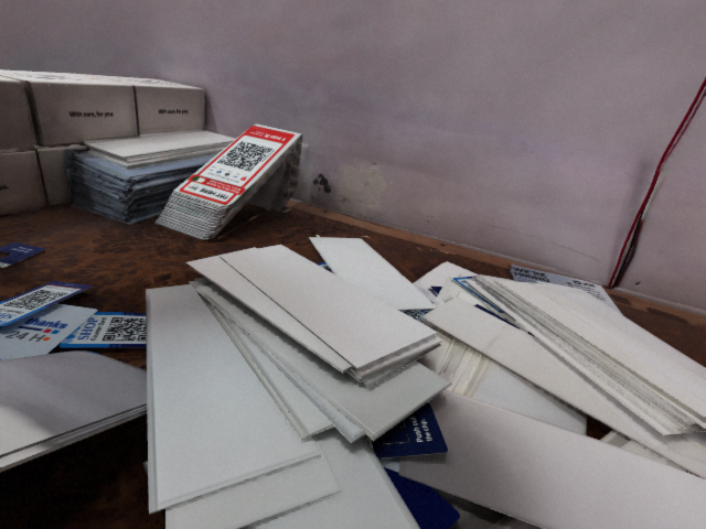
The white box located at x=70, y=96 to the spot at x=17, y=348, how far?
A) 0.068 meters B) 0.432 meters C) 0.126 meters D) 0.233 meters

B

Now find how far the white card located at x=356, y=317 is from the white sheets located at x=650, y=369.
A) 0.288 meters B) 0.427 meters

A

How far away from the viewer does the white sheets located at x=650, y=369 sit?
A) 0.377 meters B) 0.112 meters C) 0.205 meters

A

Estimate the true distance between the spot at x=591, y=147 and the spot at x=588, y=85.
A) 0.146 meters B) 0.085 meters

B

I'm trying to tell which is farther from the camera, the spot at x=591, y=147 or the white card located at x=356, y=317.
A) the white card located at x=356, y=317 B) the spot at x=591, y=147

B

